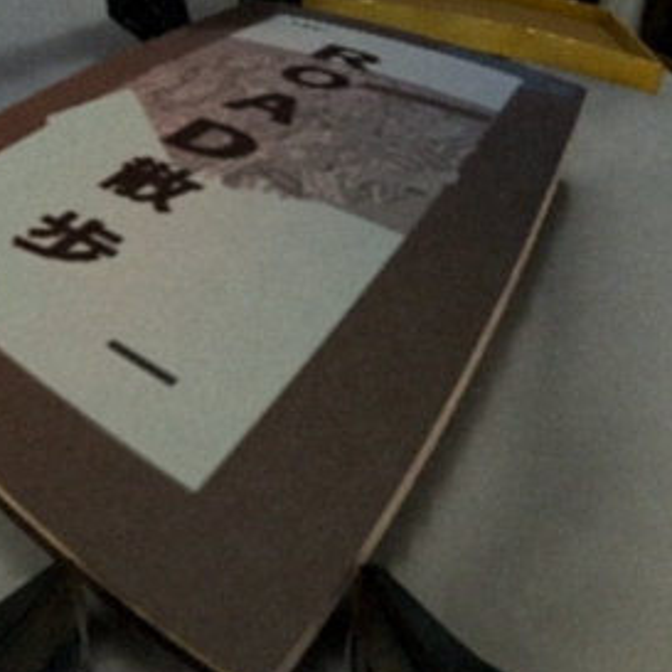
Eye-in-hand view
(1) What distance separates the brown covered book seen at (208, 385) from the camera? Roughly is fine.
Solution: about 9 cm
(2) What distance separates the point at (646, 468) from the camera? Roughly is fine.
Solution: about 13 cm
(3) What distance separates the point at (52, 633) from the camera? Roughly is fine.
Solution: about 7 cm
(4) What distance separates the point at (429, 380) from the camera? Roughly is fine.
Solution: about 10 cm
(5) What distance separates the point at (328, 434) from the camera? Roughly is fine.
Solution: about 9 cm
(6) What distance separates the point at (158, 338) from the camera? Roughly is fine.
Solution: about 9 cm
